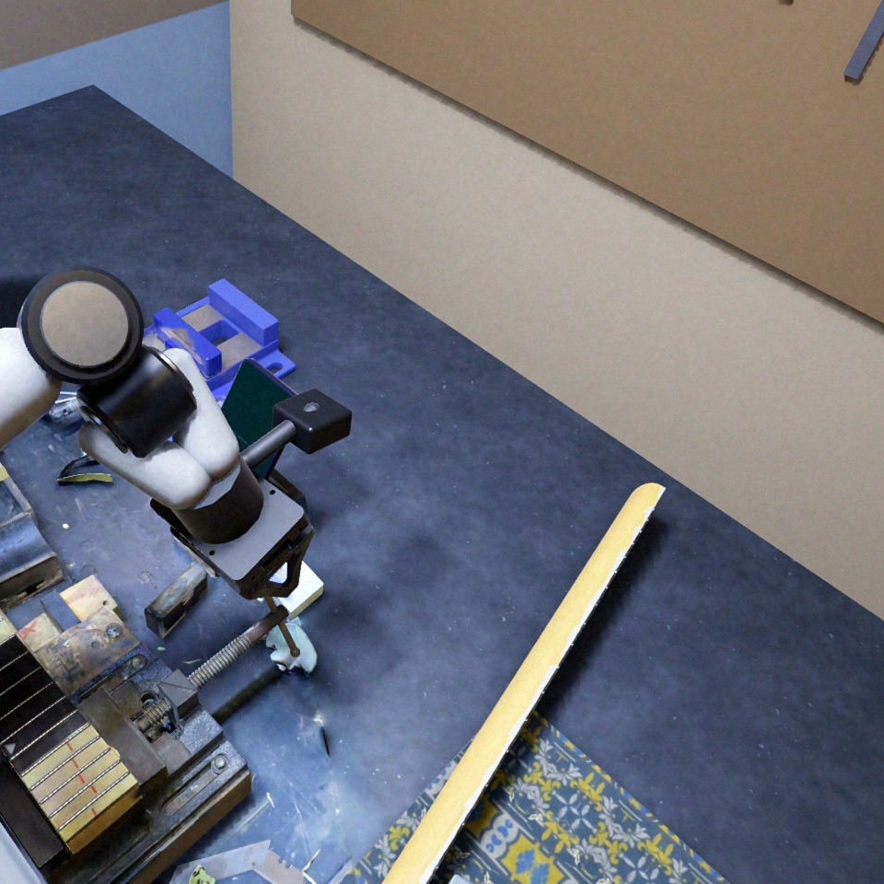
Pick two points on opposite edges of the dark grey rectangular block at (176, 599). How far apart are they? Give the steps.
Actual span ≈ 7.0 cm
Opposite edges: (149, 628), (205, 571)
Span in pixels = sqrt((205 - 149)^2 + (628 - 571)^2) = 80 px
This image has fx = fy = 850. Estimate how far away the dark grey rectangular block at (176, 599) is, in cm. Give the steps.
Distance from the camera = focal length * actual span / span in pixels = 850 * 7.0 / 80 = 74.4 cm
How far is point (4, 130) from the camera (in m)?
1.294
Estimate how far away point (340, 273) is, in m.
1.115
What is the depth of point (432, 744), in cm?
70.9
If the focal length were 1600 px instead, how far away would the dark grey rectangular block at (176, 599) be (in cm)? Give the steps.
Distance from the camera = focal length * actual span / span in pixels = 1600 * 7.0 / 80 = 140.0 cm
